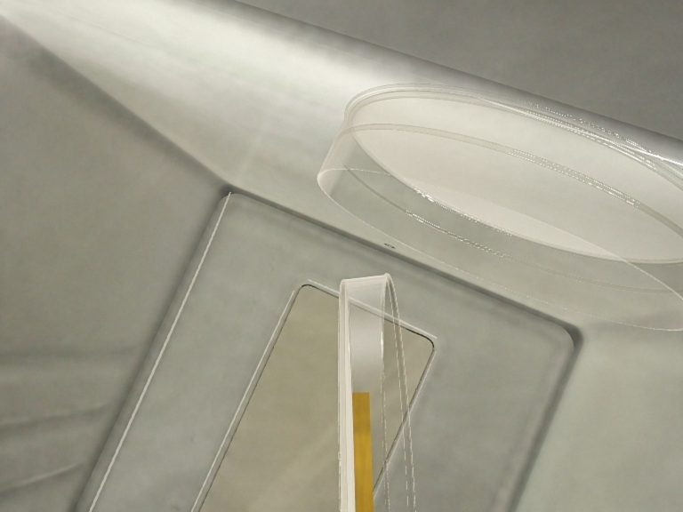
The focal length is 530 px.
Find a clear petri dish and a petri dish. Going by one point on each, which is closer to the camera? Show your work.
Clear petri dish: pixel (545, 242), depth ~ 16.3 cm
Petri dish: pixel (372, 406), depth ~ 8.8 cm
Compare the depths: 8.8 < 16.3
Closer to the camera: petri dish
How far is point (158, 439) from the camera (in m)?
0.37
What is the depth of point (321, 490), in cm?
34.6
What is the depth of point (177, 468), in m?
0.37
